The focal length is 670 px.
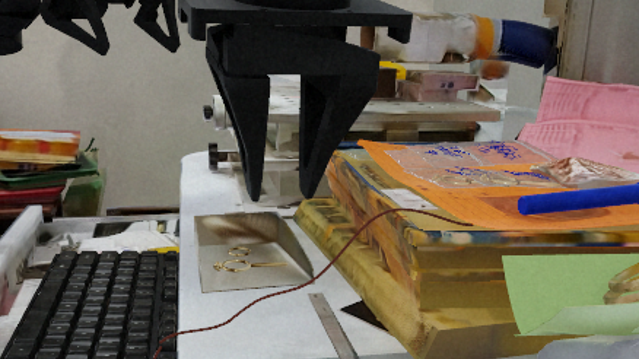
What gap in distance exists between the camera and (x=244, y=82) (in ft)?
0.97

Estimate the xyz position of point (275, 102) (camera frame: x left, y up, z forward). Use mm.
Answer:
(45, 72, 645)

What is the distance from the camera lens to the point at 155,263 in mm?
600

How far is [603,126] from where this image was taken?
61.0cm

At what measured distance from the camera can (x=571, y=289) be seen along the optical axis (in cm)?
33.8

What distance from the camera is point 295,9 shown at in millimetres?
296

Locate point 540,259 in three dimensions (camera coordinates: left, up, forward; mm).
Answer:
(-111, -41, 341)

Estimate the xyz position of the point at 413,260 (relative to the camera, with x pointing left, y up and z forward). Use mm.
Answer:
(-48, -43, 349)

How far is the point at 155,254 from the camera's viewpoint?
61.9cm

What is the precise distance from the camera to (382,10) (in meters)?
0.31

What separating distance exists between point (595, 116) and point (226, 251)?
1.187 feet

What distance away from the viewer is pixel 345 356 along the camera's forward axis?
1.093 feet

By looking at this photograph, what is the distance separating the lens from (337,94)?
1.026ft
